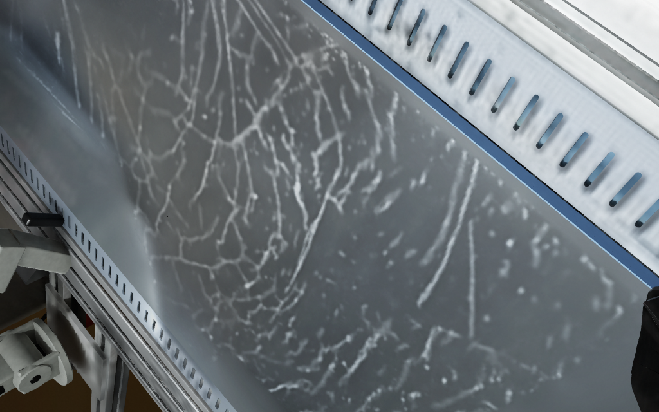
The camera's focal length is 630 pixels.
**What is the distance between the camera and pixel (86, 181)? Reply in plain English.**
The camera is 51.7 cm from pixel (86, 181).

**What is the distance between the camera and pixel (118, 397)? Reply in plain English.**
The camera is 77.0 cm from pixel (118, 397).

**What is the distance between the camera and pixel (117, 230)? Reply in plain English.**
The camera is 51.2 cm from pixel (117, 230).

**What is the distance between the camera and pixel (101, 36)? Reply in plain English.**
The camera is 40.8 cm from pixel (101, 36).

**What is the distance between the camera and pixel (111, 162)? Reply in plain English.**
The camera is 47.1 cm from pixel (111, 162).

**What is the distance between the camera and pixel (450, 402)? Reply in plain English.**
The camera is 31.1 cm from pixel (450, 402).

**depth from camera for pixel (482, 251)
Reply in plain English.**
That's 26.1 cm.

**I'd like to know the distance between pixel (482, 251) and pixel (450, 402). Reply in plain English.**
Best guess: 9.3 cm.

